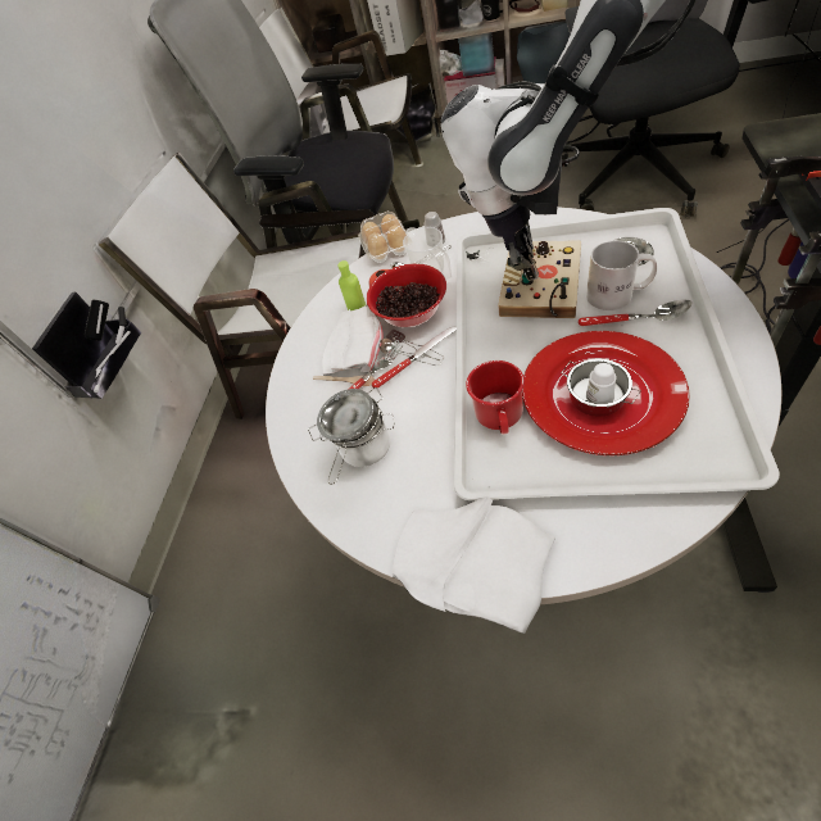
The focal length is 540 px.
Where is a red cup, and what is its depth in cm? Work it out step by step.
Location: (497, 382)
Edges: (495, 360), (495, 429)
Apparent size = 429 - 360 = 69 px
Real size ≈ 11.3 cm
Depth = focal length · real size / apparent size = 540 · 11.3 / 69 = 88.4 cm
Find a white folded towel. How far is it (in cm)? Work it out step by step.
Location: (445, 567)
Edges: (400, 536), (542, 575)
Apparent size = √((542 - 400)² + (575 - 536)²) = 147 px
Real size ≈ 21.3 cm
Depth = focal length · real size / apparent size = 540 · 21.3 / 147 = 78.2 cm
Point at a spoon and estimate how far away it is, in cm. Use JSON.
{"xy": [661, 313], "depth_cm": 97.6}
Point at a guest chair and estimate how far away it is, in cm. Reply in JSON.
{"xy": [171, 240], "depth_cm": 166.7}
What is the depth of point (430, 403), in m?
0.963
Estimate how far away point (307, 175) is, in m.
2.094
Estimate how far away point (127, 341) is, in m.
1.465
